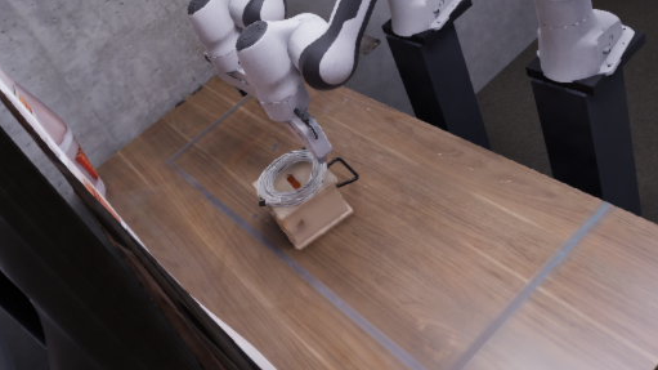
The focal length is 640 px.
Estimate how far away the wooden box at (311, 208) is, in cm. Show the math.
Physical size ≈ 21.2 cm
Edges: (282, 230), (358, 175)
Size in pixels = √((358 − 282)² + (230 − 175)²) = 94 px
Depth = focal length × physical size ÷ size in pixels = 640 × 21.2 ÷ 94 = 144.3 cm
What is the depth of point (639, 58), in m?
2.65
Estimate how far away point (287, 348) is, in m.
1.21
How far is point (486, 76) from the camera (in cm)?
287.9
